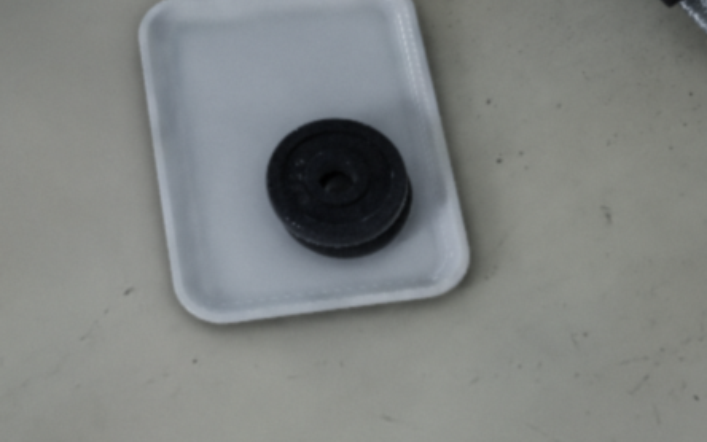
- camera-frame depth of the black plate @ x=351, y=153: 133 cm
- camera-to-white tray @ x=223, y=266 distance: 132 cm
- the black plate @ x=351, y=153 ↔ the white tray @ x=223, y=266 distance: 11 cm
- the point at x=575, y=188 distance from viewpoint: 137 cm
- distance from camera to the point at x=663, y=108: 140 cm
